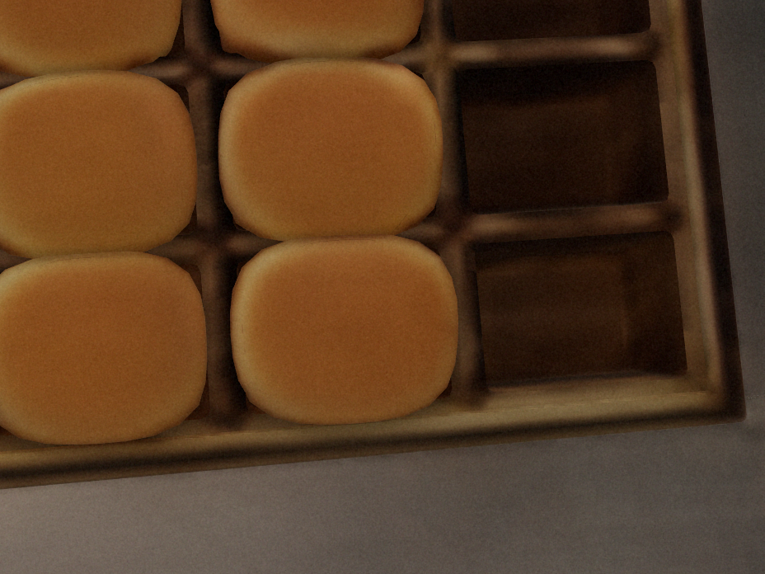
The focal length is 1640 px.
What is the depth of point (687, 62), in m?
0.46
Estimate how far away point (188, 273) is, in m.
0.43
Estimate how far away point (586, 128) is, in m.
0.49
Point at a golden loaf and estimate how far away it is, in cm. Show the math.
Pixel: (135, 170)
Endpoints: (75, 71), (86, 253)
Size in the image = √((86 - 75)² + (253 - 71)²) = 182 px
Physical size ≈ 4.8 cm
Distance = focal length × physical size / size in the image = 1640 × 4.8 / 182 = 43.3 cm
